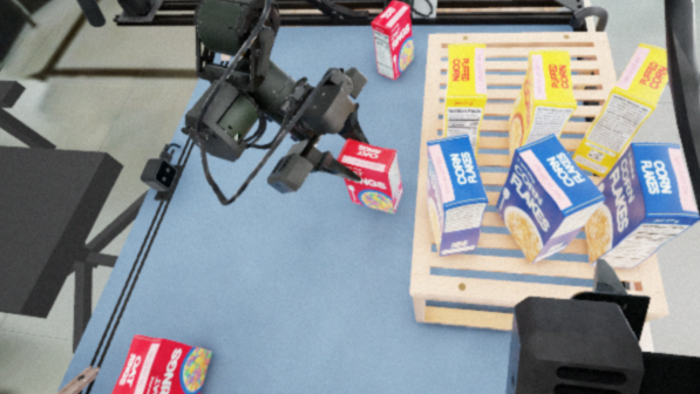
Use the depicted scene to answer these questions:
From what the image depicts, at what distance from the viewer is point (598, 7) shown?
723mm

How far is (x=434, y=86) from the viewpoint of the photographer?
21.81 inches

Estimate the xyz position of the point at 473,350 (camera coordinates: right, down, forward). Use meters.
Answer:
(0.170, 0.210, 0.547)

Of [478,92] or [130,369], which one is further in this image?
[130,369]

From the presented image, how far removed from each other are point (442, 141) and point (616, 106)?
0.172 meters

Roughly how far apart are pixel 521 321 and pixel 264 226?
581 mm

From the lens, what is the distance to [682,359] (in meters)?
0.127

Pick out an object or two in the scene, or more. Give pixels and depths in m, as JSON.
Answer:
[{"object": "blue cereal box", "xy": [454, 235], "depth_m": 0.388}, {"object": "red cereal box", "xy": [379, 171], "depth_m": 0.517}]

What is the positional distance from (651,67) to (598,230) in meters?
0.163

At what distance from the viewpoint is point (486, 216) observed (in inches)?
17.84

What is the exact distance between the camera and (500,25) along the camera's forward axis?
32.03 inches

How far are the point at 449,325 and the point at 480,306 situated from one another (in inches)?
2.05

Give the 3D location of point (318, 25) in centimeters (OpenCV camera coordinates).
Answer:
(-7.0, -39.0, 90.4)

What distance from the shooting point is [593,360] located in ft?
0.437

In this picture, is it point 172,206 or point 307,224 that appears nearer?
point 307,224

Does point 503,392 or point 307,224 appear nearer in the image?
point 503,392

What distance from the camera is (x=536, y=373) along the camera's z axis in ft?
0.460

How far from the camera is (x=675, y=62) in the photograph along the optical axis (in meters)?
0.091
